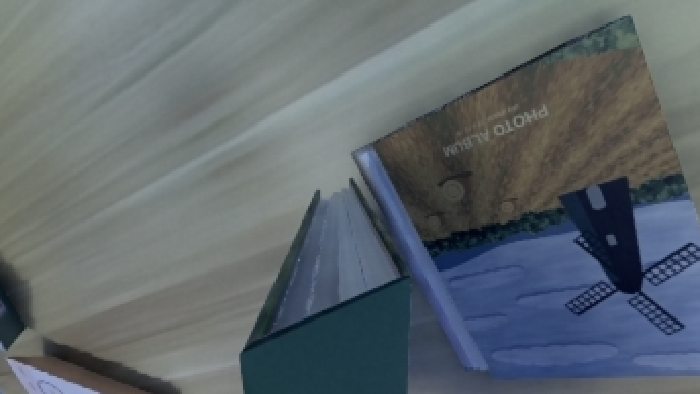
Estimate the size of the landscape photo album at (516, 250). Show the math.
True size ~ 15.4 cm
Edge pixels: (419, 283), (689, 193)
Apparent size = sqrt((689 - 419)**2 + (283 - 193)**2) = 285 px
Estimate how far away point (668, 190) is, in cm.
17.9
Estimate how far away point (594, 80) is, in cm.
17.2
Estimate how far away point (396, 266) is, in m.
0.12
